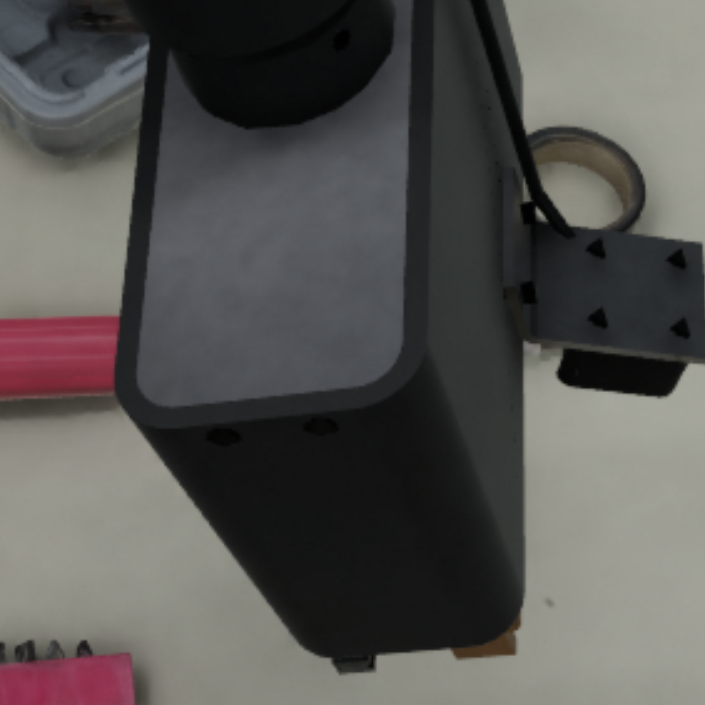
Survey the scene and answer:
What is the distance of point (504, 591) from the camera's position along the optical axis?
362 millimetres

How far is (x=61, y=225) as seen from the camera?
24.09 inches

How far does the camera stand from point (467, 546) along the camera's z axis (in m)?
0.34

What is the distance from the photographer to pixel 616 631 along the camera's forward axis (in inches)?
21.79

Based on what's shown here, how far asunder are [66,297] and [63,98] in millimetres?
57

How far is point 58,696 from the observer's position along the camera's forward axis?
521mm

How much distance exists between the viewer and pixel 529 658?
21.54 inches

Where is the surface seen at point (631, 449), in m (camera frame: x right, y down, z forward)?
(0.079, 0.027, 0.585)

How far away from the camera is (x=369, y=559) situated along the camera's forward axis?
342mm

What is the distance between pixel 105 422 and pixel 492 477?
245 millimetres

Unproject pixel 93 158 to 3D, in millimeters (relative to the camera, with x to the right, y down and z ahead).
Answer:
(-77, -57, 626)

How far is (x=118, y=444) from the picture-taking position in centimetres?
57.3
